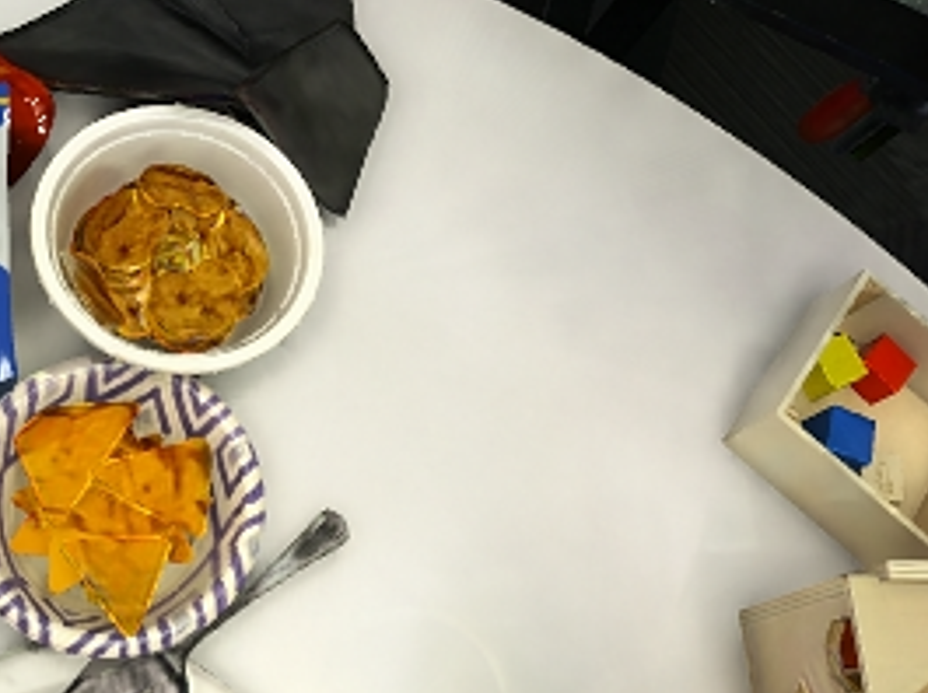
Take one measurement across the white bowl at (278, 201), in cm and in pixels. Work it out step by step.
Real size ≈ 15.5 cm
Opposite edges: (28, 239), (322, 239)
Size in pixels = 322 − 28 = 294 px
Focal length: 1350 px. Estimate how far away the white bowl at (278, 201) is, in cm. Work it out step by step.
Distance from the camera = focal length × real size ÷ size in pixels = 1350 × 15.5 ÷ 294 = 71.2 cm
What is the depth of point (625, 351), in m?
0.836
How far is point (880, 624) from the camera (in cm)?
65.9
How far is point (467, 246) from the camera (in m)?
0.834
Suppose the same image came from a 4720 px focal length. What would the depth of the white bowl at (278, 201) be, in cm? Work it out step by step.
Distance from the camera = focal length × real size ÷ size in pixels = 4720 × 15.5 ÷ 294 = 248.8 cm
